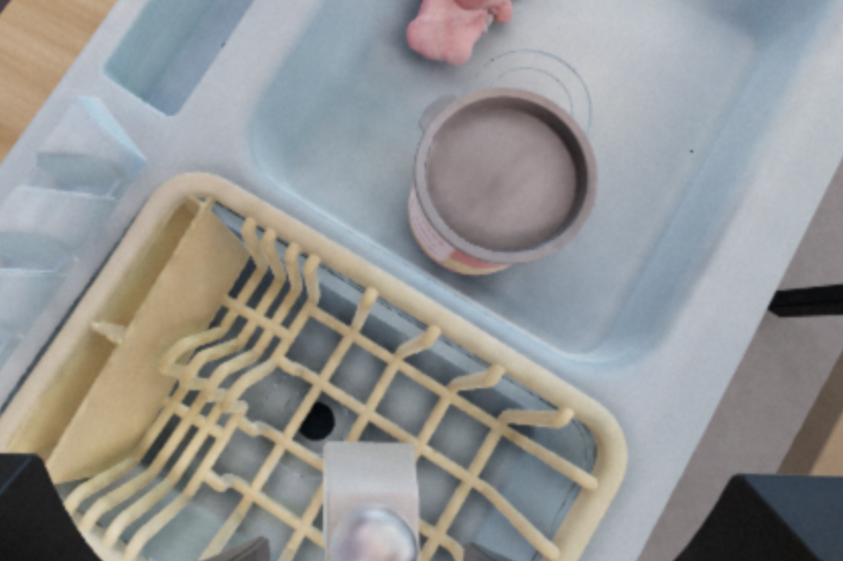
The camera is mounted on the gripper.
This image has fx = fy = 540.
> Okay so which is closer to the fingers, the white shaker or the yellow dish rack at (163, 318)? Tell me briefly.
I'd say the white shaker.
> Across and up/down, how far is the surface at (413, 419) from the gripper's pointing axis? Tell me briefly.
You'd move 0.020 metres right and 0.028 metres down.
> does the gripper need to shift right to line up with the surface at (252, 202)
no
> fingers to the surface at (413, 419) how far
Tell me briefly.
Roughly 0.098 metres.
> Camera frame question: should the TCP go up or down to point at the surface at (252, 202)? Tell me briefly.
Up from the camera's view.
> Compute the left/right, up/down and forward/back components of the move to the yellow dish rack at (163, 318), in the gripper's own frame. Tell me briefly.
Move 0.075 metres left, 0.033 metres up and 0.069 metres forward.
